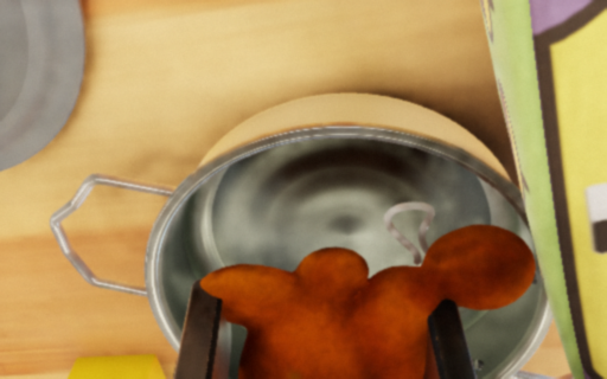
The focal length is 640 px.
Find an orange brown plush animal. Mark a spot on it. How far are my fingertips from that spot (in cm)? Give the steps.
Where the fingertips would meet: at (321, 297), depth ~ 14.9 cm
Orange brown plush animal: at (333, 303), depth ~ 13.5 cm
Forward = object depth - fingertip depth = 13.5 - 14.9 = -1.4 cm
Right of the fingertips ~ 0.2 cm
Down from the fingertips ~ -0.1 cm
Straight-line distance = sqrt(forward**2 + right**2 + down**2) = sqrt((-1.4)**2 + 0.2**2 + (-0.1)**2) = 1.4 cm
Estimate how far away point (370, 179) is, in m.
0.165
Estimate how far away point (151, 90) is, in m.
0.157
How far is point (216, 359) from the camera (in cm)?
12.5
